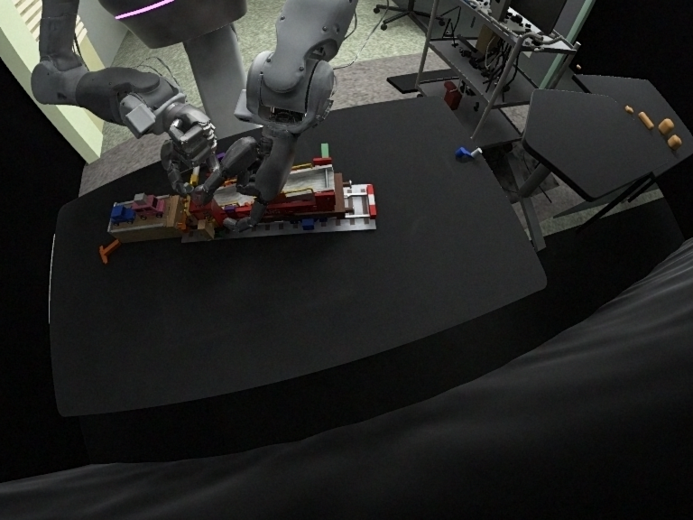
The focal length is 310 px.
Prompt: Find the depth of the tower truss at (x=327, y=207). Roughly is fine.
Response: 56 centimetres.

Prompt: Distance of the spot at (x=212, y=218) from the lens? Roughly is fine.
Response: 54 centimetres.

Prompt: What's the z-distance of the pink van at (x=147, y=209) from the camera? Roughly is fine.
Response: 55 centimetres.

Prompt: From the camera's point of view, which is nearer: the spot at (x=452, y=352) or the spot at (x=318, y=231)?
Response: The spot at (x=318, y=231).

Prompt: Distance of the blue car at (x=116, y=217) from the lens? Roughly is fine.
Response: 54 centimetres.

